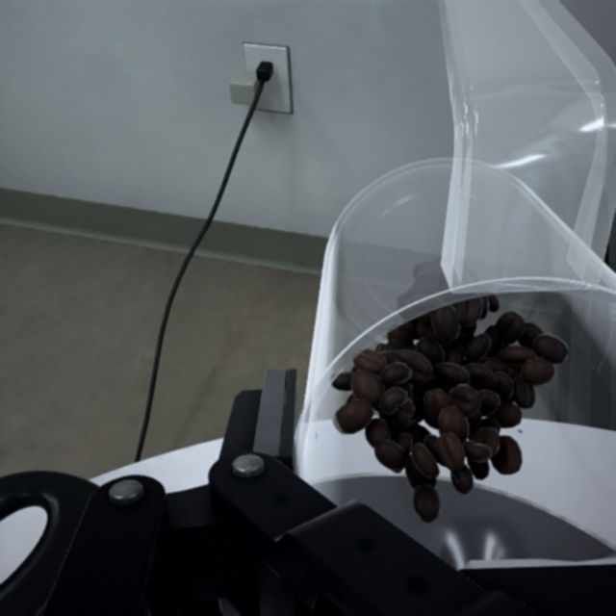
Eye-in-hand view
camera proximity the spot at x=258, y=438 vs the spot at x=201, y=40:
The spot at x=258, y=438
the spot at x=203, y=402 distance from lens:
1.27 m
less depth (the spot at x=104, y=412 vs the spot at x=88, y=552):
The spot at x=88, y=552
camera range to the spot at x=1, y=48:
1.27 m
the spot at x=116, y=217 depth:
1.52 m
